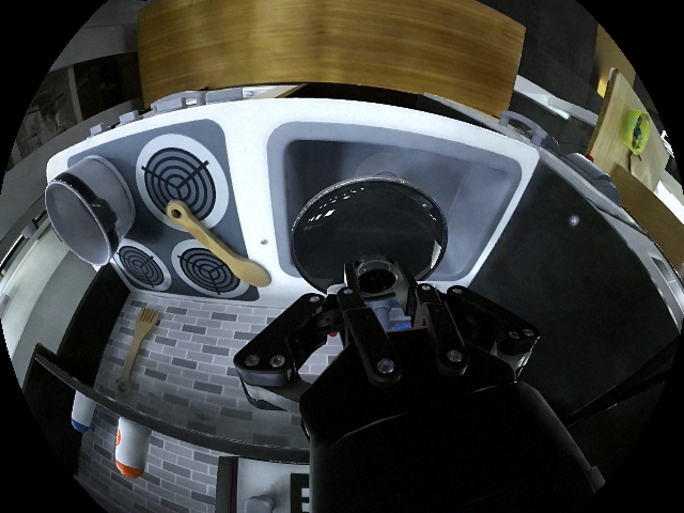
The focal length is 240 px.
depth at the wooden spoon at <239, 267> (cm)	27.0
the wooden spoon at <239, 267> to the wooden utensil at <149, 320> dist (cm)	20.4
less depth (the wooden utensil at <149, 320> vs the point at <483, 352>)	point at <483, 352>
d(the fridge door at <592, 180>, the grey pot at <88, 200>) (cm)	55.8
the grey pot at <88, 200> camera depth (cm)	13.0
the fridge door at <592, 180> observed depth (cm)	16.9
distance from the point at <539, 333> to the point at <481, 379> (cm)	4.4
